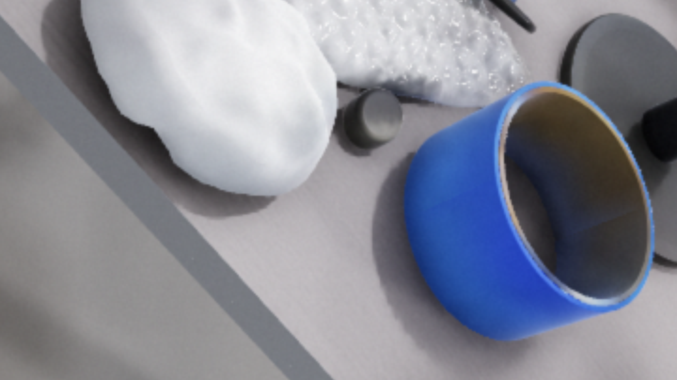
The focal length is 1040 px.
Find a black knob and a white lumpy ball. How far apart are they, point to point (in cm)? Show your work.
Black knob: pixel (375, 119), depth: about 33.2 cm
White lumpy ball: pixel (228, 96), depth: about 27.3 cm
Gap across the image: about 3.3 cm
Depth gap = 33.2 - 27.3 = 5.9 cm
Total distance = sqrt(gap across the image^2 + depth gap^2) = sqrt(3.3^2 + 5.9^2) = 6.8 cm
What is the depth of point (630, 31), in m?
0.47
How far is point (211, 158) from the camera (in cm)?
27.6
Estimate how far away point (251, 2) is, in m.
0.28
